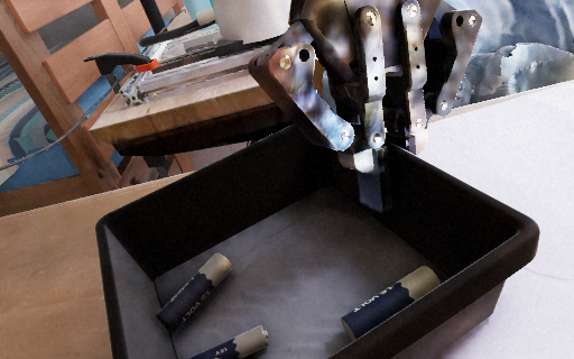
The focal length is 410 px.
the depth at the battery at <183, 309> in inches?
Approx. 8.8 inches.

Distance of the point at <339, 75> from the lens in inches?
Approx. 8.2 inches.

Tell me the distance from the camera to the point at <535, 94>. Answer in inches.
Approx. 13.0 inches.

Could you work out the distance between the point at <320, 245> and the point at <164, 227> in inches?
Approx. 3.9 inches.

